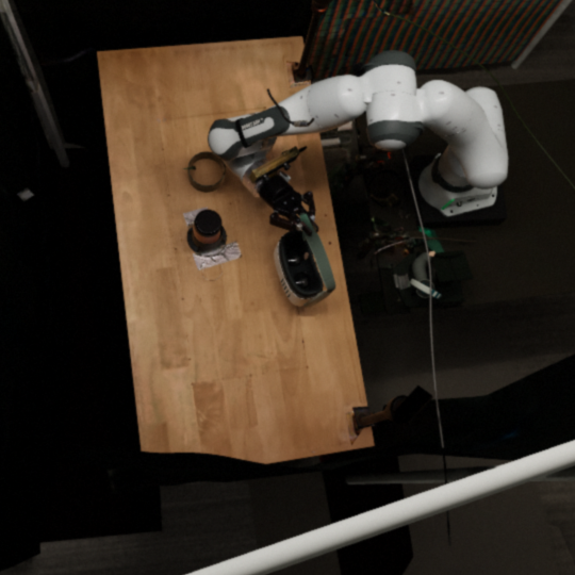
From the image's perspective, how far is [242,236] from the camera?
7.426 ft

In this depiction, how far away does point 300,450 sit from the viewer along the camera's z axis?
7.053ft

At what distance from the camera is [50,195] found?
2650 millimetres

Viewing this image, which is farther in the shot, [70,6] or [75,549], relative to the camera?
[75,549]

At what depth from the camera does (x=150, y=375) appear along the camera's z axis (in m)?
2.145

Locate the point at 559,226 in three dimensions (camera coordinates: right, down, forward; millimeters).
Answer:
(799, -180, 2437)

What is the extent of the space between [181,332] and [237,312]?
15.9cm

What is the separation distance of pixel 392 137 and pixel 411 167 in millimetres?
649

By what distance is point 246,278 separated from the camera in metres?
2.238

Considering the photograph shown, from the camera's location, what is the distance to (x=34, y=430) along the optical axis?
2280 mm

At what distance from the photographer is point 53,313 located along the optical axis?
2.376m

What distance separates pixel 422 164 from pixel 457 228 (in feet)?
0.694

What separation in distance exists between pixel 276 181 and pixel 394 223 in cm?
47.5

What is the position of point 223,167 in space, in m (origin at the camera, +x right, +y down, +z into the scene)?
(-0.177, -0.330, 2.280)

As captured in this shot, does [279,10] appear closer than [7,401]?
No

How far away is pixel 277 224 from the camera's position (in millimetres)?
2025

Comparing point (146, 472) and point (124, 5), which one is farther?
point (124, 5)
